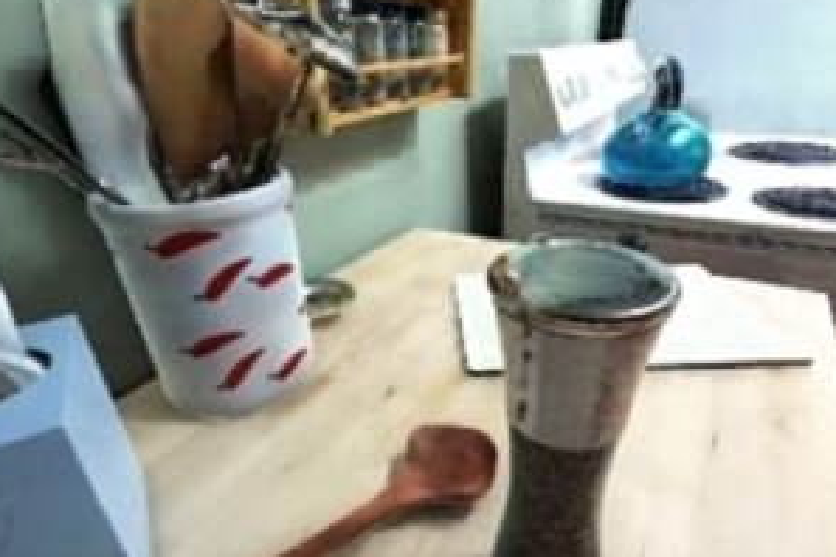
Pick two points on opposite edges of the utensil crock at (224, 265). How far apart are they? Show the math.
Real size ~ 12.6 cm
Opposite edges: (132, 304), (295, 236)
Apparent size = sqrt((295 - 132)**2 + (304 - 236)**2) = 177 px
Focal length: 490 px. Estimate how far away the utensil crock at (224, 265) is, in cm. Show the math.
Depth = focal length * real size / apparent size = 490 * 12.6 / 177 = 34.9 cm
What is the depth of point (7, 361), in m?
0.225
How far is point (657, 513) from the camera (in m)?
0.299
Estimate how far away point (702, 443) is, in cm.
34.8
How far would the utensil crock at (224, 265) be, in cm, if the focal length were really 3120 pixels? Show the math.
Depth = focal length * real size / apparent size = 3120 * 12.6 / 177 = 222.1 cm
